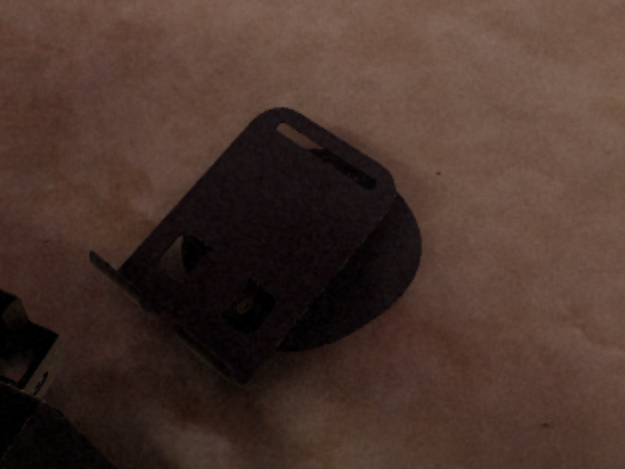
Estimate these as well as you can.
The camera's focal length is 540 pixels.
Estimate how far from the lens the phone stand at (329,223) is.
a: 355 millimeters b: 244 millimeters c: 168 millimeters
c

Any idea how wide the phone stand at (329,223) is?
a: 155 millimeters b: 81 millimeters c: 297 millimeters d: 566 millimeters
b

